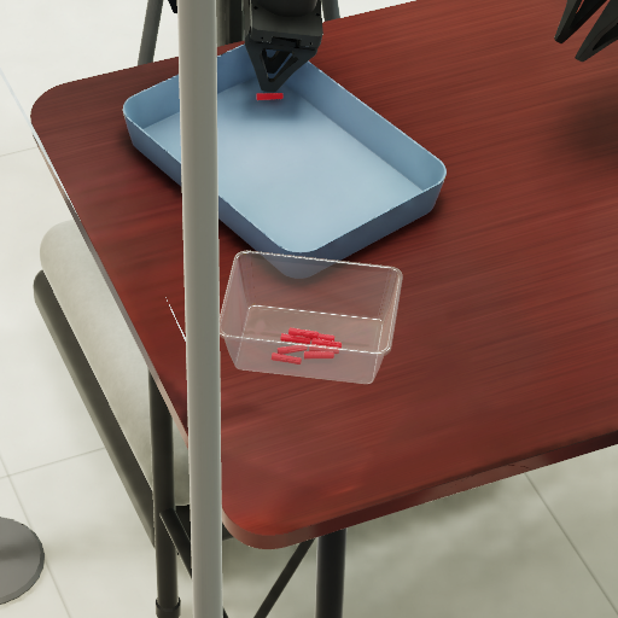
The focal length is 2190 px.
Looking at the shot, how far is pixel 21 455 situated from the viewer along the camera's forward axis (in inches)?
108.27

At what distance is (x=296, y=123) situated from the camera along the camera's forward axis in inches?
81.11

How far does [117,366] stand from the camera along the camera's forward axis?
259.3cm

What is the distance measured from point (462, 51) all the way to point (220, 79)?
0.813 feet

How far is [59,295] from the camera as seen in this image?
272.3 centimetres

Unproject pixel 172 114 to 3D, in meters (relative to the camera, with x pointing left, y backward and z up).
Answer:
(0.129, -2.063, 0.184)

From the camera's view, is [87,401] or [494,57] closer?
[494,57]

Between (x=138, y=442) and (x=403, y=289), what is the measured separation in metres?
0.709

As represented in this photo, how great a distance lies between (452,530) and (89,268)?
55.0 cm

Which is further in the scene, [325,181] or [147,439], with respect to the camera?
[147,439]

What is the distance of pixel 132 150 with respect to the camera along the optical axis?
6.663ft

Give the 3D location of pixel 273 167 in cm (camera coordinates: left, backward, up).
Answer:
(3.3, -201.4, 13.0)

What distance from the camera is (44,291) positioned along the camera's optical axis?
9.218 ft

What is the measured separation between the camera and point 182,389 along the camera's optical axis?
1808 mm

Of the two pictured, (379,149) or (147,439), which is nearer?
(379,149)

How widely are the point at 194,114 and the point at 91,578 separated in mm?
1419

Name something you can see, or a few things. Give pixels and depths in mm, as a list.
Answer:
- clear plastic container (263,292): 1876 mm

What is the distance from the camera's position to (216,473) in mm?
1491
